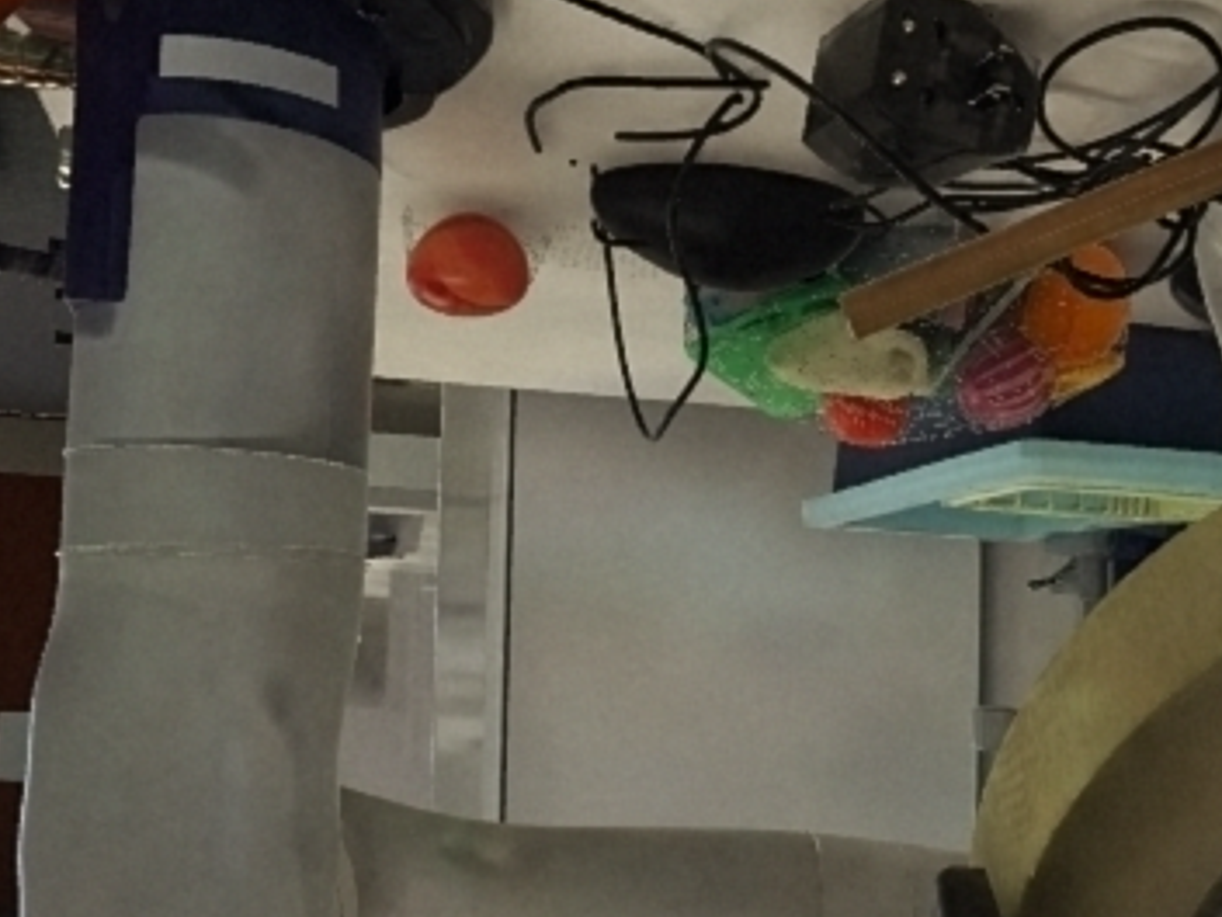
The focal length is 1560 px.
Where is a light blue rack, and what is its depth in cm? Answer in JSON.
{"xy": [980, 501], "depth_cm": 105.8}
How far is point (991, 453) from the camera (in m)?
0.947
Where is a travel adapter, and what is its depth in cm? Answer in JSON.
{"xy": [904, 71], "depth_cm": 50.2}
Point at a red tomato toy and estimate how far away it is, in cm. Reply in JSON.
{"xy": [449, 265], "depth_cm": 75.4}
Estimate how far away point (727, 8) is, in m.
0.529
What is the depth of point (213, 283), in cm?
46.0
